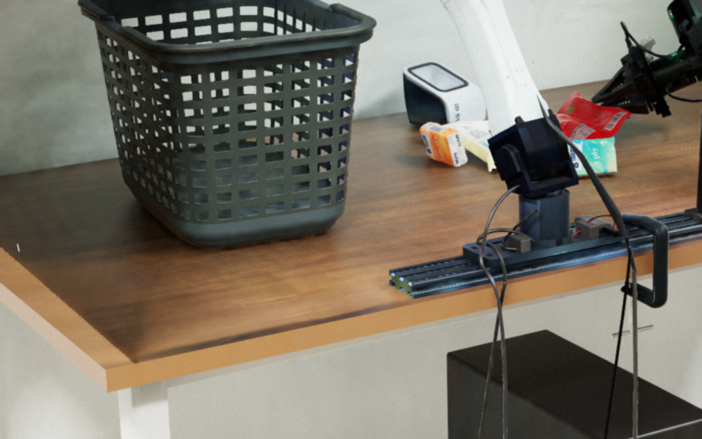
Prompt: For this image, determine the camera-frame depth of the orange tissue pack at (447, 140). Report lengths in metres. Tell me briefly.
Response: Maybe 2.72 m.

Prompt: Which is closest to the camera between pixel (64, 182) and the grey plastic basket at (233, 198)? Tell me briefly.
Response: The grey plastic basket at (233, 198), it seems.

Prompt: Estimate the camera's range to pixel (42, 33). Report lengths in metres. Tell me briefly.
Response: Roughly 2.75 m from the viewpoint.

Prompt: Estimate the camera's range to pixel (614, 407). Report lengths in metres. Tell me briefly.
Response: 2.70 m or so.

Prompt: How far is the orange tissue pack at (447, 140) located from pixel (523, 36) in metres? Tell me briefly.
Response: About 0.49 m, straight-line.

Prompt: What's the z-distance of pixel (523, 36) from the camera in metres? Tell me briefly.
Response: Roughly 3.15 m.

